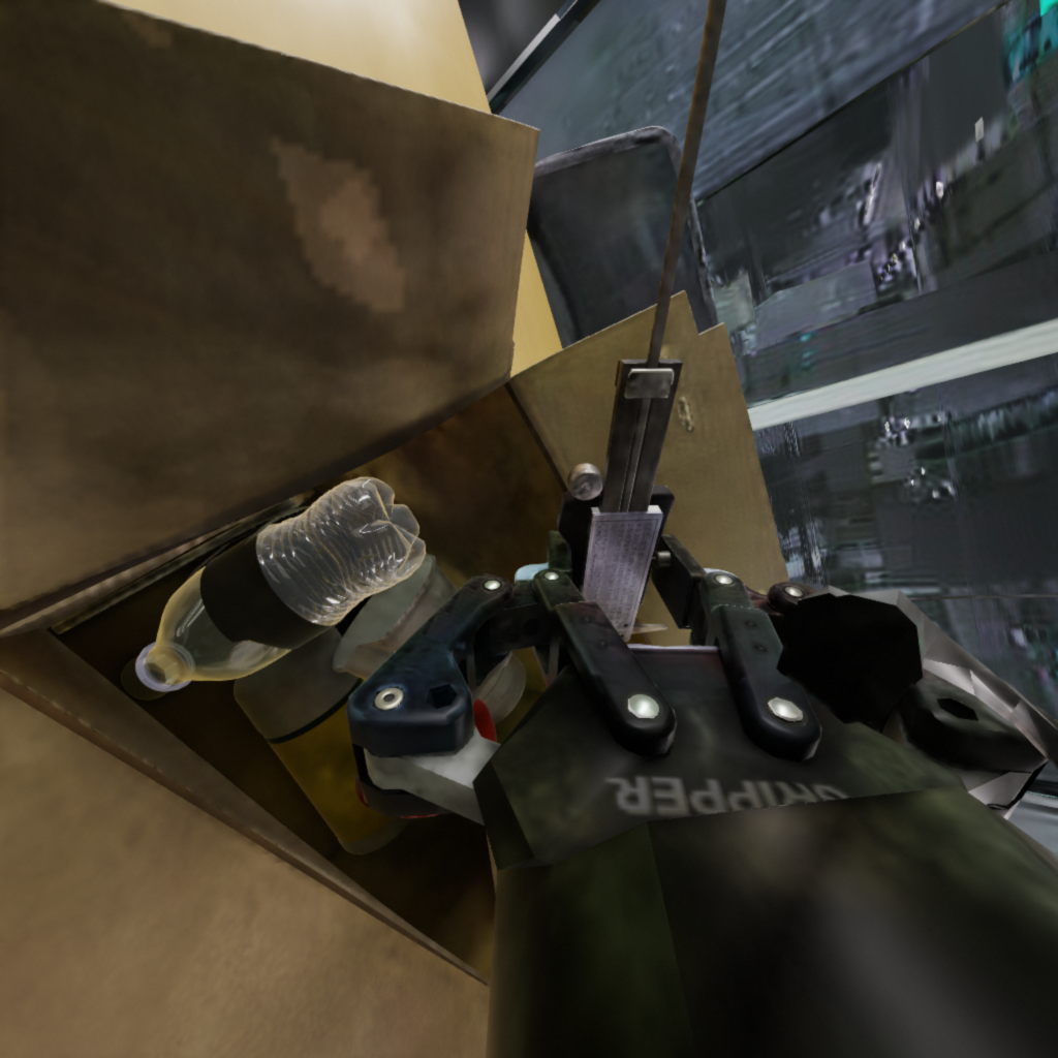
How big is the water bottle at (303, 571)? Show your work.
True span ≈ 16.6 cm
Endpoints: (139, 679), (405, 505)
Apparent span = sqrt((405 - 139)^2 + (679 - 505)^2) = 318 px
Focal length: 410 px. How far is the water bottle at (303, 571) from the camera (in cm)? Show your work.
Depth = focal length * true span / apparent span = 410 * 16.6 / 318 = 21.4 cm
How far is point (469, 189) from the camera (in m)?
0.107
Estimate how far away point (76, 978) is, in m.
0.063
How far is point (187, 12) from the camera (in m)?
0.310
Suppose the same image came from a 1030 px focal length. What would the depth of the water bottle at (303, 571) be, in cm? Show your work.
Depth = focal length * true span / apparent span = 1030 * 16.6 / 318 = 53.8 cm
